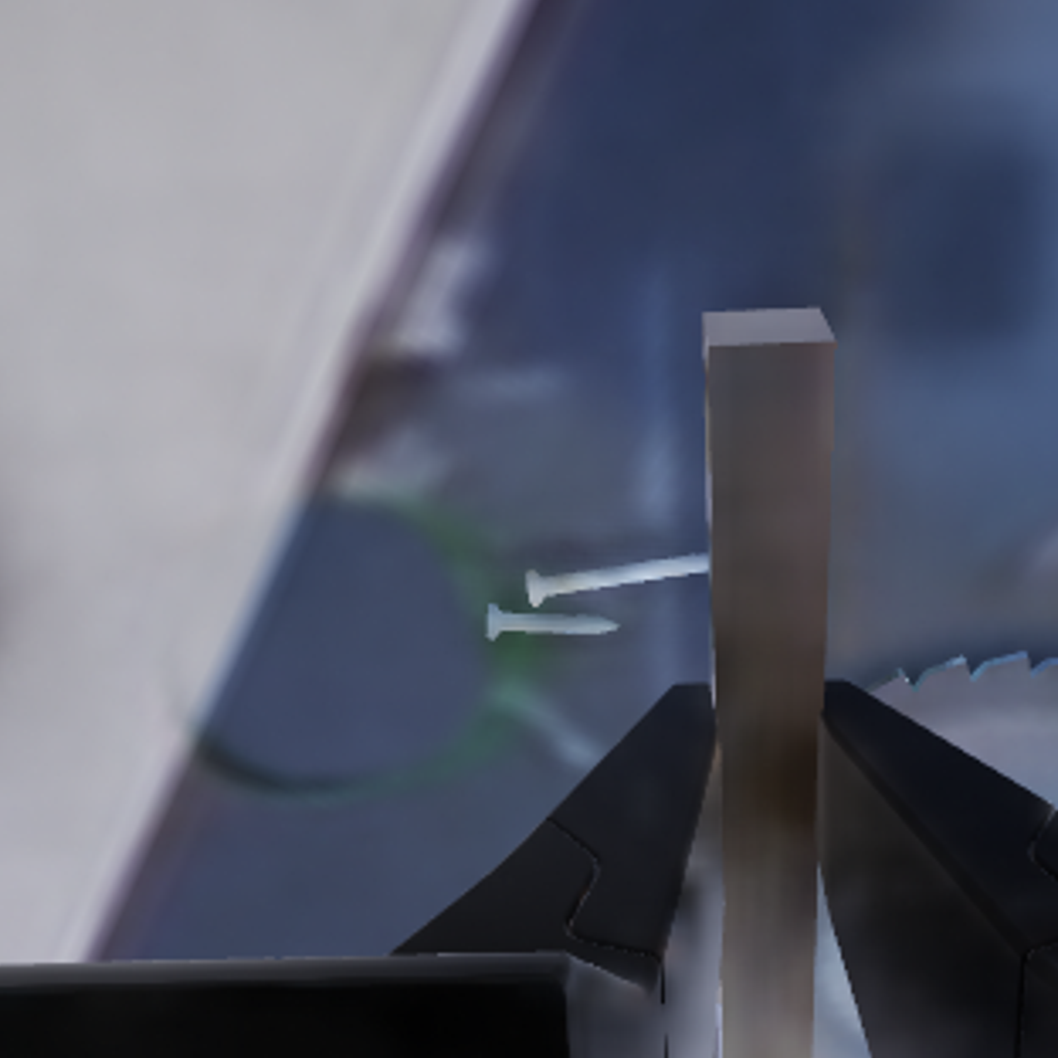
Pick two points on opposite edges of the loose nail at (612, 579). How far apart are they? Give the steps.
True span ≈ 2.5 cm
Endpoints: (529, 588), (701, 571)
Span in the image = √((701 - 529)² + (588 - 571)²) = 173 px
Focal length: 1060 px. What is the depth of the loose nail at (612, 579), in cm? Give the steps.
Depth = focal length · true span / span in the image = 1060 · 2.5 / 173 = 15.3 cm
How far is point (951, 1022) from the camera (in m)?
0.066
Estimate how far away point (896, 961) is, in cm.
7.6
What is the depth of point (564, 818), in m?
0.073
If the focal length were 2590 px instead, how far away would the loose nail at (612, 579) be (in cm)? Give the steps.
Depth = focal length · true span / span in the image = 2590 · 2.5 / 173 = 37.4 cm
